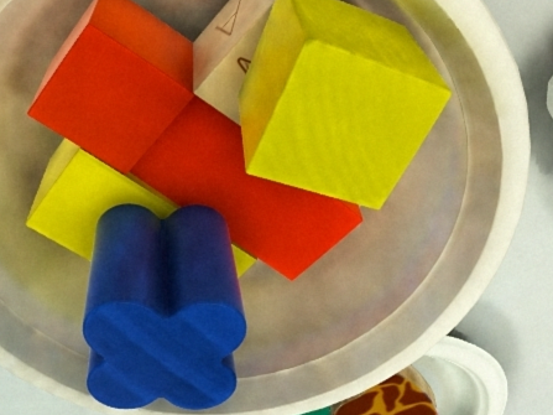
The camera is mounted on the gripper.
- distance camera to the wooden letter block near (240,16): 13.2 centimeters
- less depth (the spot at pixel (12,263) vs the blue block near (184,280)): the blue block near (184,280)
- depth to the red cube near (121,78): 12.7 centimeters
- farther target (the spot at pixel (505,155), the spot at pixel (12,154)): the spot at pixel (12,154)
- deeper object, the spot at pixel (325,337) vs the spot at pixel (173,337): the spot at pixel (325,337)
- the spot at pixel (87,185) distance from lens: 14.2 centimeters
- straight-line distance the red cube near (121,78) to the spot at pixel (505,155): 8.8 centimeters
